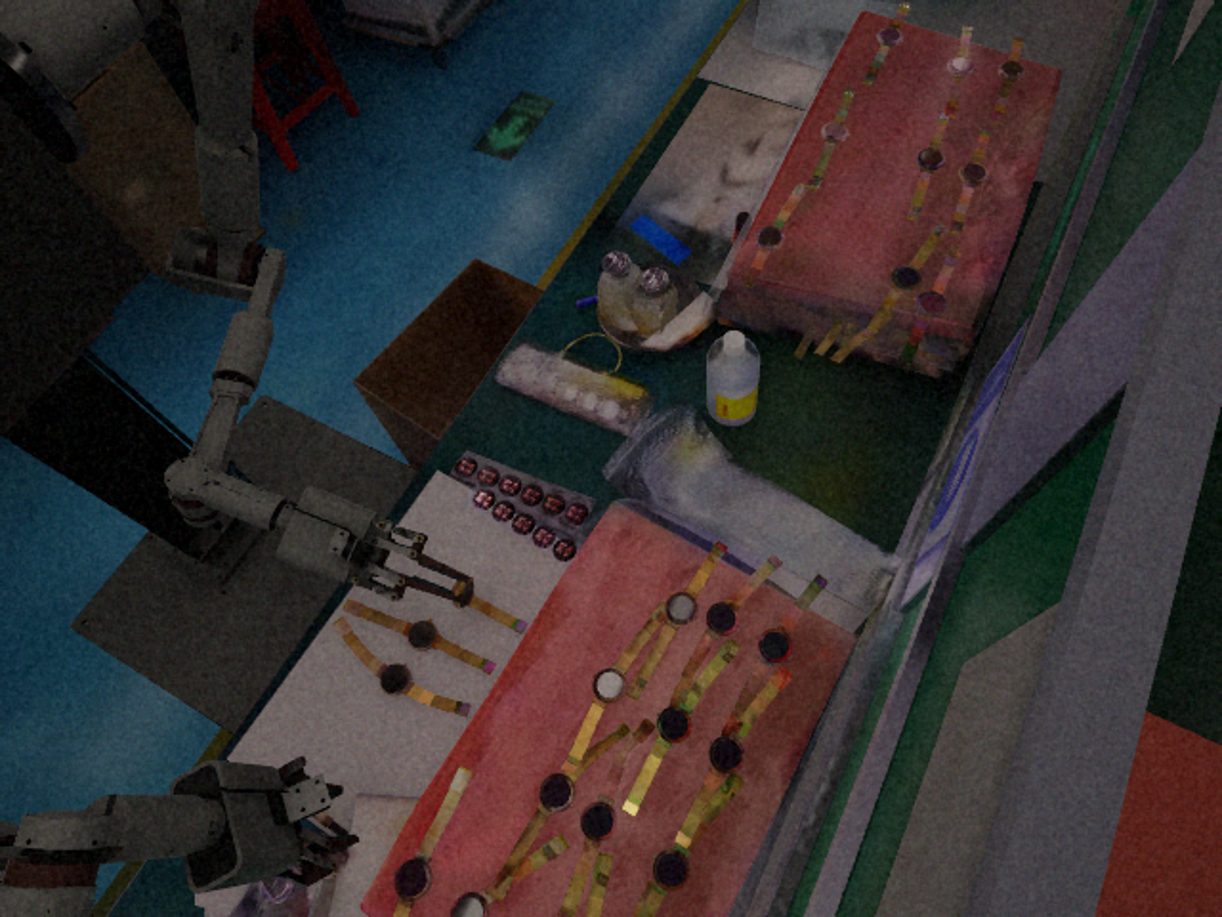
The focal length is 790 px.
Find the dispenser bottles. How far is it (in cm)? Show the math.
Position in the image: (629, 304)
Opposite edges: (598, 280), (675, 314)
Size in pixels = sqrt((675 - 598)^2 + (314 - 280)^2) = 84 px
Real size: about 12.7 cm
Distance from the camera = focal length * real size / size in pixels = 790 * 12.7 / 84 = 119.4 cm
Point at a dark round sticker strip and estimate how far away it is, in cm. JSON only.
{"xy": [529, 526], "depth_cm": 106.5}
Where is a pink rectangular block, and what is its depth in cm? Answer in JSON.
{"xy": [604, 618], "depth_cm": 94.0}
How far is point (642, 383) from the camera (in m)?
1.148
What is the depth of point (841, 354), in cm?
103.0
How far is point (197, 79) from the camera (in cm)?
83.1
